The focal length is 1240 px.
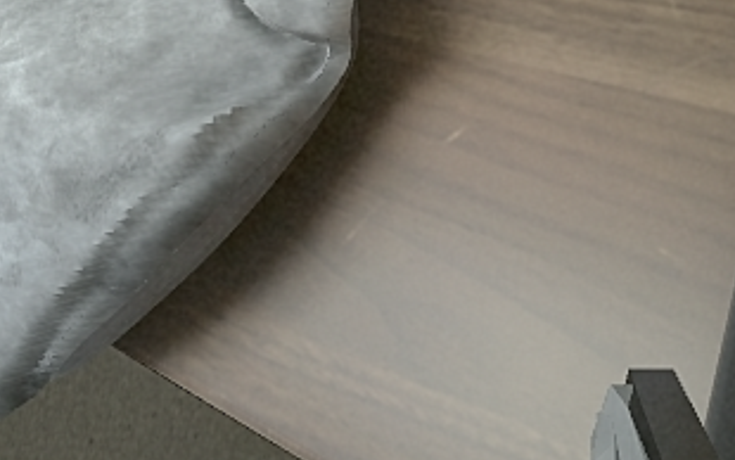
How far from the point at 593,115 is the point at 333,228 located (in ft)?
0.247

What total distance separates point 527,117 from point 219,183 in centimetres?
7.6

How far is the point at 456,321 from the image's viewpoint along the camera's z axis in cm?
29.4

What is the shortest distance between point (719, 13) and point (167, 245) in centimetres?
13.9

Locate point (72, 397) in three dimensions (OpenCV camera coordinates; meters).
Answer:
(-0.406, 0.231, 1.684)

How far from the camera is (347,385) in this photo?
308 millimetres

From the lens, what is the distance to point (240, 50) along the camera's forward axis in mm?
304

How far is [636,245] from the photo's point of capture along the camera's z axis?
0.272 meters

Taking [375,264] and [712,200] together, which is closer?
[712,200]

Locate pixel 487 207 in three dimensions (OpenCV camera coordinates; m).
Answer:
(0.028, -0.005, 0.296)

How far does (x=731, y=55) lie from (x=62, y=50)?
0.532 ft

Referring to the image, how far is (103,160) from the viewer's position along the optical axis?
30.6 centimetres

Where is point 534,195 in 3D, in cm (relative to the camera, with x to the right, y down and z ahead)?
(3.8, -0.8, 28.9)

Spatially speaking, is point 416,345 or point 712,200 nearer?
point 712,200

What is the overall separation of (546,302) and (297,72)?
0.082 m

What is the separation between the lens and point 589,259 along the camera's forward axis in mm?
278

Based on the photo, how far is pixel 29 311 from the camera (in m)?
0.322

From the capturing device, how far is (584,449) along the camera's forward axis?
0.879 ft

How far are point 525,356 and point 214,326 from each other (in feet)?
0.317

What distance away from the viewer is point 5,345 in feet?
1.093

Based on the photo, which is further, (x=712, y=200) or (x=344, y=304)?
(x=344, y=304)
